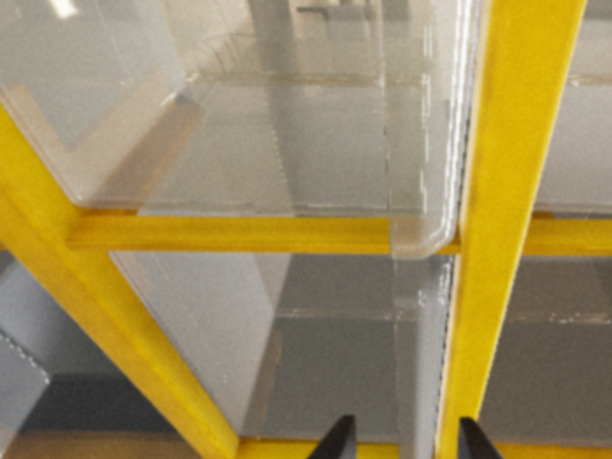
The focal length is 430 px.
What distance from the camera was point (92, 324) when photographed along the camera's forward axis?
0.122 meters

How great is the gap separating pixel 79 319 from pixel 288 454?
104 mm

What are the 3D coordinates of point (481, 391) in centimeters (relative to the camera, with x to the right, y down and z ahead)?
(5.3, 4.8, 11.7)

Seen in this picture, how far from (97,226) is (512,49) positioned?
9.1 cm

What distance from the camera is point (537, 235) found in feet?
0.264

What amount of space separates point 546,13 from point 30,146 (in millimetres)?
94

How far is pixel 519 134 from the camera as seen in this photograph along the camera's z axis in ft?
0.205

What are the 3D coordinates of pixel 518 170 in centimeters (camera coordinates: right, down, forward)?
(3.6, -1.0, 6.7)

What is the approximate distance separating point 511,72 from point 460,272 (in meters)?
0.043

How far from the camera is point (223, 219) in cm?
10.1

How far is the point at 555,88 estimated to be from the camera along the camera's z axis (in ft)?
0.186

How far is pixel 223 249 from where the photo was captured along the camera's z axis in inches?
3.79

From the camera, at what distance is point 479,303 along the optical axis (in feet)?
0.298

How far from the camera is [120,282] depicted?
0.120 metres

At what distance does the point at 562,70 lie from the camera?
55mm

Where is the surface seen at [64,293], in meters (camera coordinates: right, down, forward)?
(-0.053, 0.015, 0.114)
